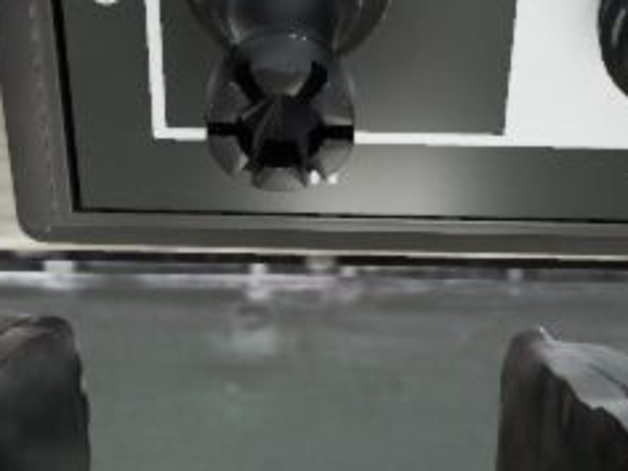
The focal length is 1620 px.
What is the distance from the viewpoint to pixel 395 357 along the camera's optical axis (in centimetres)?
18.9

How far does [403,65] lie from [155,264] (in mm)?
48

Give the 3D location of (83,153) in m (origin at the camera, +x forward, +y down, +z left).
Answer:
(0.154, -0.008, 0.022)

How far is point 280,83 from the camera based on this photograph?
11.7 centimetres

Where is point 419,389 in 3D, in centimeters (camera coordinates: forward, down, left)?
(19.2, 1.8, -1.2)

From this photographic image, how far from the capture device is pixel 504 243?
16.0cm

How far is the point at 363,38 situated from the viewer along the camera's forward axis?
0.456 ft

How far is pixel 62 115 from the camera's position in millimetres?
151

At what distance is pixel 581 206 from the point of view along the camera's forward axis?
15.6 cm

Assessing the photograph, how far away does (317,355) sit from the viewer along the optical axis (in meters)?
0.189

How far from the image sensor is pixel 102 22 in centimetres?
14.5

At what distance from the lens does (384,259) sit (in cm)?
18.3

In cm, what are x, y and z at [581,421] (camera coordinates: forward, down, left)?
(7.7, 0.9, -1.3)
